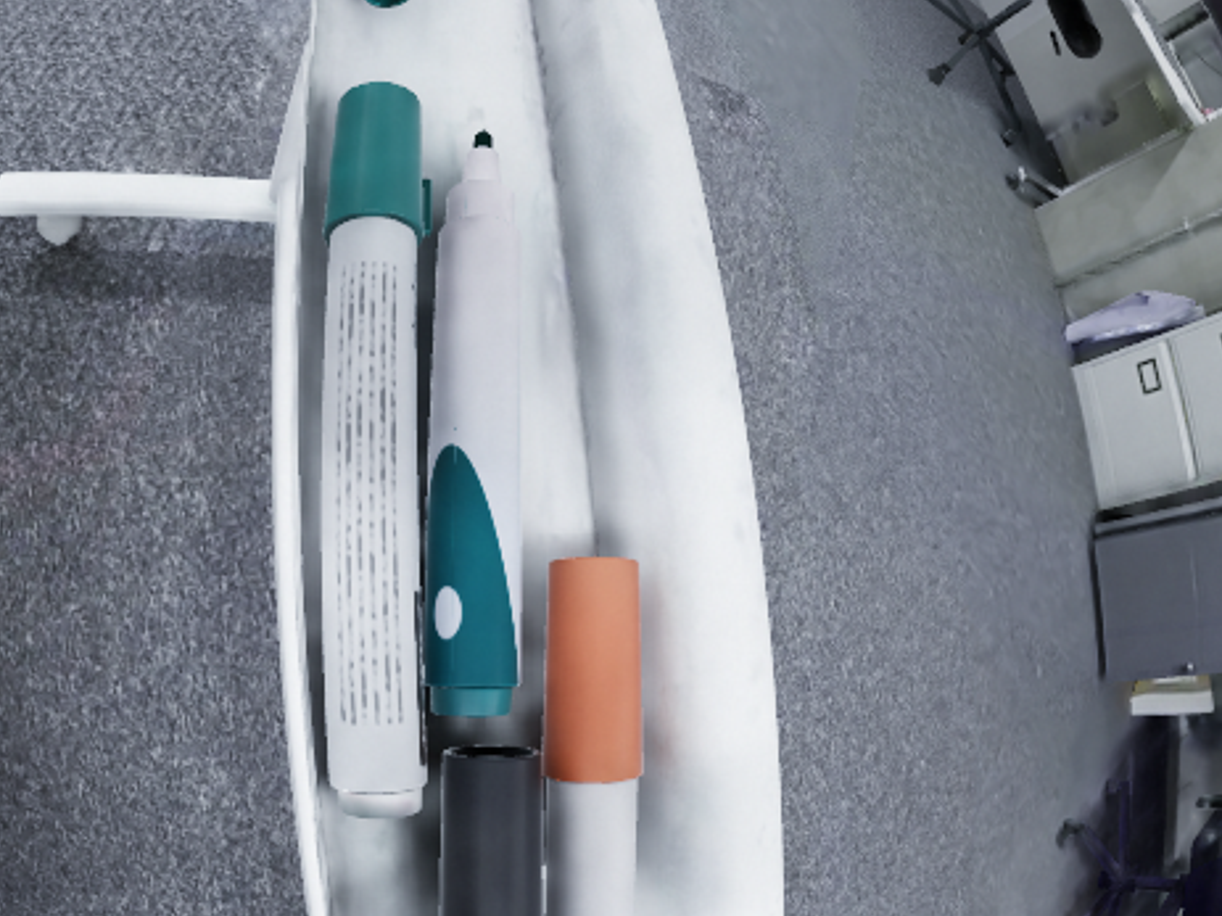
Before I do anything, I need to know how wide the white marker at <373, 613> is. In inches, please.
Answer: Roughly 0.6 inches
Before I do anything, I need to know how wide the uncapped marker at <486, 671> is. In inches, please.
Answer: Roughly 0.7 inches
